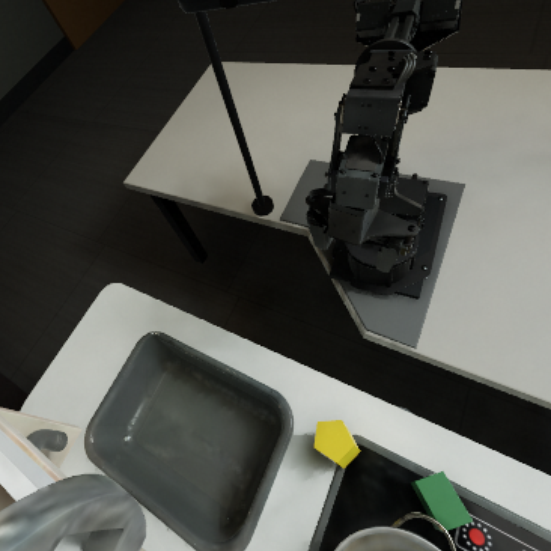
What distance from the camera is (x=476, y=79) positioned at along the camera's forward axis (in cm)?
83.1

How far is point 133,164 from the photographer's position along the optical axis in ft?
5.021

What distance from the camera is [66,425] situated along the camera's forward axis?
457 millimetres

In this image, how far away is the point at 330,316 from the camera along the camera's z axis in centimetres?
110.1

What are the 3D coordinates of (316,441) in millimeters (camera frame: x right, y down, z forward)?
(30, 160, 411)

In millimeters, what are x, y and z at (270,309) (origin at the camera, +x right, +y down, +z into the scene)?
(-41, 85, 1134)

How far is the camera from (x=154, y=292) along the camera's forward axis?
47.90 inches

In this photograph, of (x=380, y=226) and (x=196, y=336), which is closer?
(x=380, y=226)

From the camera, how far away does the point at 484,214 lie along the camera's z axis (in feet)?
2.258

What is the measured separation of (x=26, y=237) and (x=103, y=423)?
132.9cm

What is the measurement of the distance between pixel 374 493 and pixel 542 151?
25.01 inches

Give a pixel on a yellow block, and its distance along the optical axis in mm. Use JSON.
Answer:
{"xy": [336, 447], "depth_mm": 404}

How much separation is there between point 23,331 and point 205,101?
1.019m

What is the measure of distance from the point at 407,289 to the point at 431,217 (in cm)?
14.1

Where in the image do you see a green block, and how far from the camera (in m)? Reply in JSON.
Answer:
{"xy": [438, 488], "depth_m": 0.385}

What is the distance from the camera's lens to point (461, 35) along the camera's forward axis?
154.0 centimetres

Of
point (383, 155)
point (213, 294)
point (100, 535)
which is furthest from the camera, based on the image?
point (213, 294)

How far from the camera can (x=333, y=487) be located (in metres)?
0.426

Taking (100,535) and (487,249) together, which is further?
(487,249)
